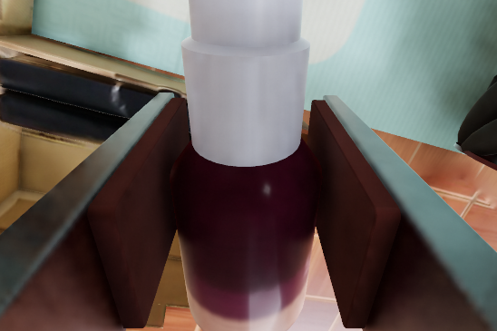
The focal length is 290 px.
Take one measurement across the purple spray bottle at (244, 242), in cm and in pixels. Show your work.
Actual size ≈ 2.7 cm
Edges: (179, 244), (313, 241)
Size in the image = √((313 - 179)² + (244 - 241)²) = 134 px
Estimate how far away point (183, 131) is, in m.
0.07
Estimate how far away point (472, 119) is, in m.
0.26
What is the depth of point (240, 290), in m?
0.06
